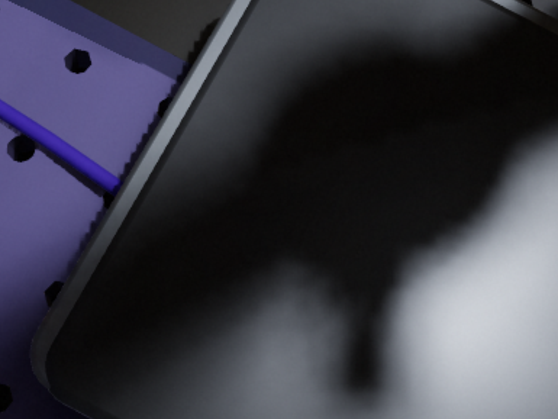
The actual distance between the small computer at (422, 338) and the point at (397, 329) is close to 0.5 cm.
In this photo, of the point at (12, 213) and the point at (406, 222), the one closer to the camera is the point at (406, 222).
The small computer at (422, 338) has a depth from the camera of 18.6 cm.
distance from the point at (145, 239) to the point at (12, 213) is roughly 5.2 cm
